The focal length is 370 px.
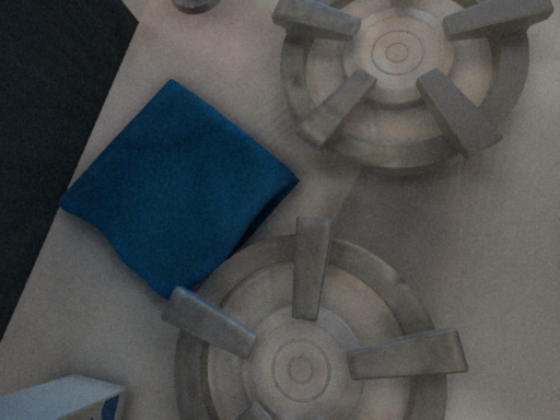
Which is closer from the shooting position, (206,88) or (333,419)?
(333,419)

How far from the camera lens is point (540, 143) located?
0.19 meters

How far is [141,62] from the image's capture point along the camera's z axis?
0.24m

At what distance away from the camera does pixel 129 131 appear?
0.729 ft

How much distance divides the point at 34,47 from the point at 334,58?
0.533 ft

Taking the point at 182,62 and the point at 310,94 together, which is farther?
the point at 182,62

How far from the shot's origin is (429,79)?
0.18 m

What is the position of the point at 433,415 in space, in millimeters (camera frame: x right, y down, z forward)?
(67, 89, 159)

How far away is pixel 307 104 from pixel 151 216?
4.23 inches

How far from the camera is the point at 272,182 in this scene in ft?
0.65

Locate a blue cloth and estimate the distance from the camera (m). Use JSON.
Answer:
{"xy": [164, 195], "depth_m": 0.209}

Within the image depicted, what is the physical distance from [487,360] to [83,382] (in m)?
0.20

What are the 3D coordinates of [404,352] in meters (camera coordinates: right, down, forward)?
(0.052, 0.060, 0.153)

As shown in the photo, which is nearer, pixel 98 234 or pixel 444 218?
pixel 444 218

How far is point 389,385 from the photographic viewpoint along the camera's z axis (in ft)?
0.56

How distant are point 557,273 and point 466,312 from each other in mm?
45

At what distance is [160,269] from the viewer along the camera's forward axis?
0.20m

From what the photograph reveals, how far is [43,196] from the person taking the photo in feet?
0.76
